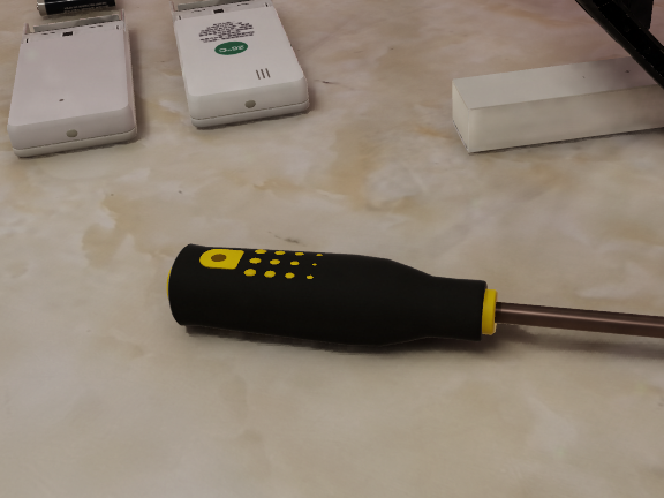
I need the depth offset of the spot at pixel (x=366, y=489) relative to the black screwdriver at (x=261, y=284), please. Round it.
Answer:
About -4 centimetres.
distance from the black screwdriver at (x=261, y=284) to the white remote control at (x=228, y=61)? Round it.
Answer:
About 18 centimetres.
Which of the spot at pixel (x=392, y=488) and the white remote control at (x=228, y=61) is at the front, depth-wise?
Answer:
The spot at pixel (x=392, y=488).
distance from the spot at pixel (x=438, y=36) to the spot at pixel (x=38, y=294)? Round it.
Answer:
About 25 centimetres.
